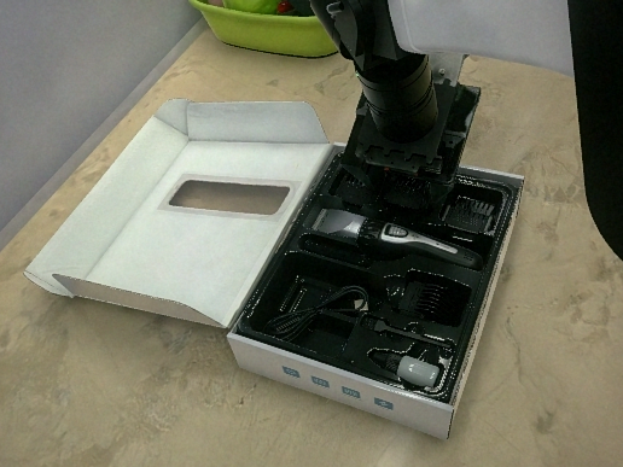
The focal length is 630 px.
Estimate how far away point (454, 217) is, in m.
0.643
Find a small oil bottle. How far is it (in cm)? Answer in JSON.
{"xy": [409, 369], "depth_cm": 52.8}
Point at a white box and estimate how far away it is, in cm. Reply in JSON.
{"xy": [184, 192], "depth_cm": 75.0}
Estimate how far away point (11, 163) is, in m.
0.775
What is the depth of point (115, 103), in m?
0.913
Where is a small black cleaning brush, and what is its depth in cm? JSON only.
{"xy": [371, 325], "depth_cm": 57.2}
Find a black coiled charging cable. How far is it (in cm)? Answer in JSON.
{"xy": [273, 328], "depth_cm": 62.4}
